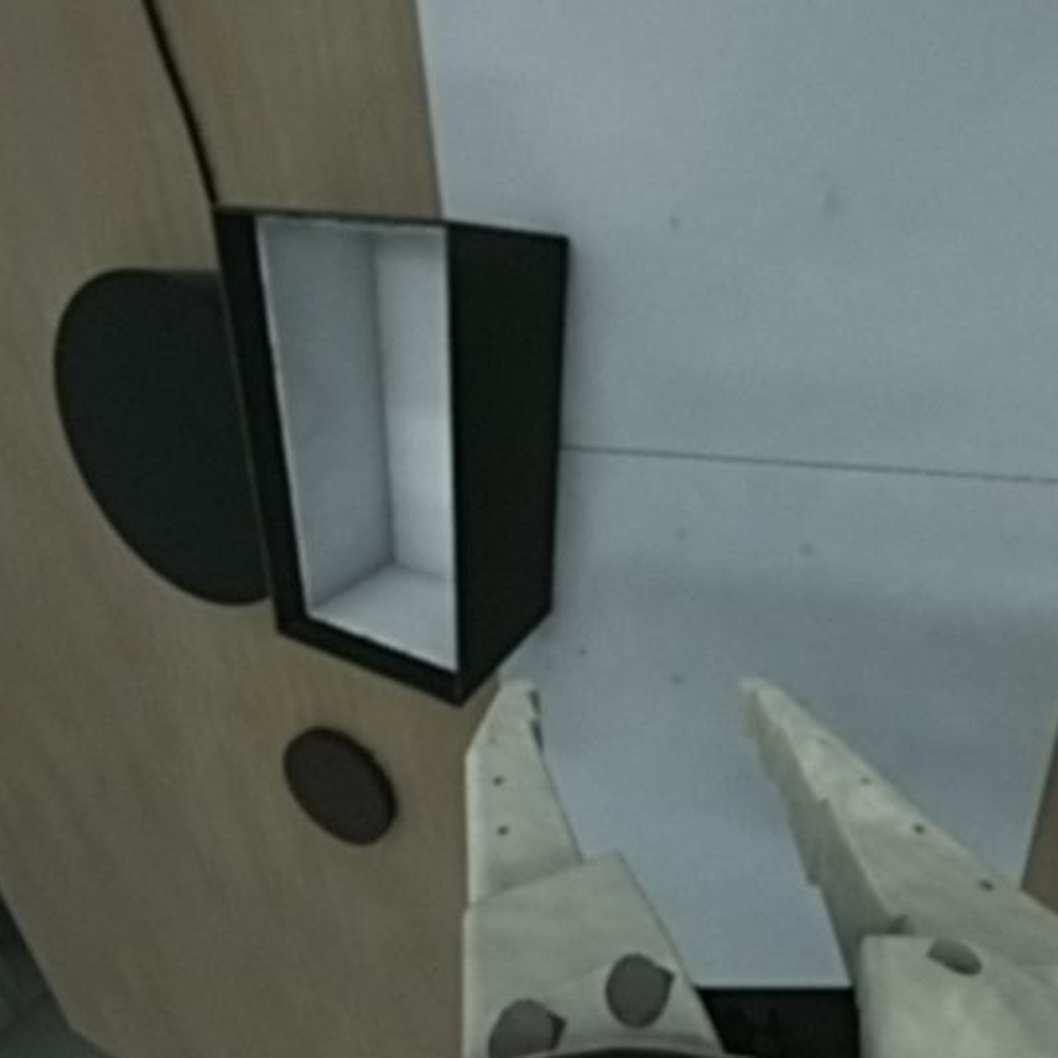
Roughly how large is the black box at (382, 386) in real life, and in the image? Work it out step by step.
Physical span ≈ 15.1 cm
Opposite edges: (369, 673), (390, 215)
Span in the image = √((390 − 369)² + (673 − 215)²) = 458 px
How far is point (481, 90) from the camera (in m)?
0.19
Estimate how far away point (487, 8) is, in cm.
18.1
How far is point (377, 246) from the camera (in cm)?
21.8
